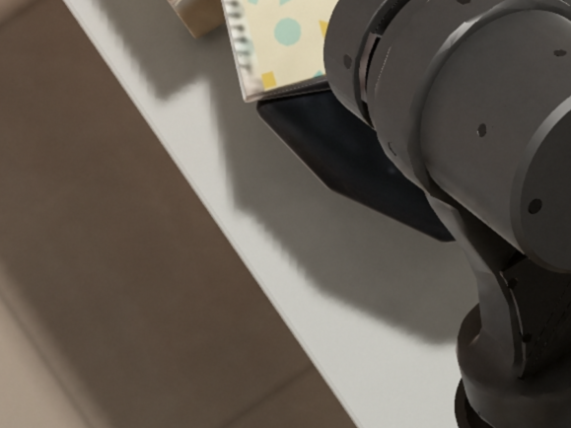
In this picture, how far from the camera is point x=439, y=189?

78.0 centimetres

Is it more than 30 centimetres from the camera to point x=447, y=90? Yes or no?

yes

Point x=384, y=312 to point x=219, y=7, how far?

18.1 centimetres

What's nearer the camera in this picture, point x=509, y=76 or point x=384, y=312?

point x=509, y=76

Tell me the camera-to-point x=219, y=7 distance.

141.9 centimetres

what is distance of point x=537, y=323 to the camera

82.0 centimetres

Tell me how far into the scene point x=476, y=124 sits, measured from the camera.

74.4 centimetres

